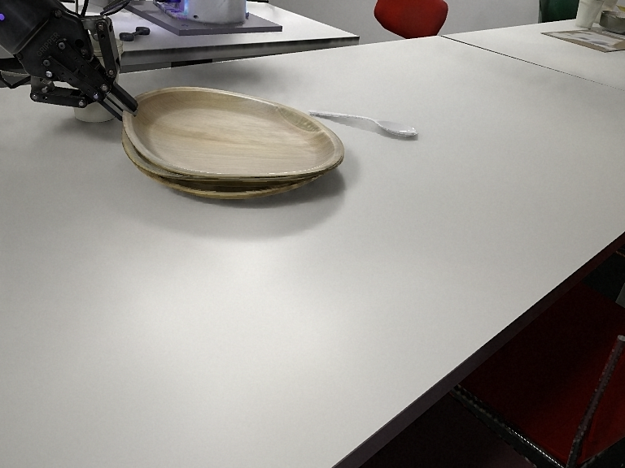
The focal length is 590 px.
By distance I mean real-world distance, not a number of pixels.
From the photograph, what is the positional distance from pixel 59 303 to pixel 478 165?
0.57m

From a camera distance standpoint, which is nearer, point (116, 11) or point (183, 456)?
point (183, 456)

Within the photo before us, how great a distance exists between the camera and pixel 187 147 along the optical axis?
0.68m

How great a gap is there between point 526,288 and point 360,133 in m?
0.39

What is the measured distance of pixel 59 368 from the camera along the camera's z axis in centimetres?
40.3

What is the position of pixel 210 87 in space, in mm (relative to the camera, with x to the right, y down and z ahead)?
(-166, -238, 965)

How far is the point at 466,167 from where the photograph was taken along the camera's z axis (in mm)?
803

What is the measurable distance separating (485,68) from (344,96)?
1.527 ft

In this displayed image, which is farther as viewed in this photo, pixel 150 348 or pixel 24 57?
pixel 24 57

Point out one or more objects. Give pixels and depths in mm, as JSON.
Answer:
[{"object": "light brown plate", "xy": [229, 142], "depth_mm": 719}, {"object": "brown card", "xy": [588, 37], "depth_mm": 1816}, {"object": "white plastic spoon", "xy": [401, 128], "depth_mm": 892}, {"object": "cup", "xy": [594, 6], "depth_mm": 1939}, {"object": "grey bowl", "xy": [612, 22], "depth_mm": 1940}]

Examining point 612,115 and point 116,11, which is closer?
point 612,115

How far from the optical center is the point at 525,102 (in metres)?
1.12

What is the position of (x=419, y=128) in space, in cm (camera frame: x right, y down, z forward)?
(16.5, -16.2, 91.6)

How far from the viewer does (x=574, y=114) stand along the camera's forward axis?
3.580 ft

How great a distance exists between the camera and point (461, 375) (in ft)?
1.54

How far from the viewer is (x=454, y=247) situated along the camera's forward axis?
24.11 inches

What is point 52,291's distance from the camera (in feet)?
1.55

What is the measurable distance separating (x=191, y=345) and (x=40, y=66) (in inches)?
14.84
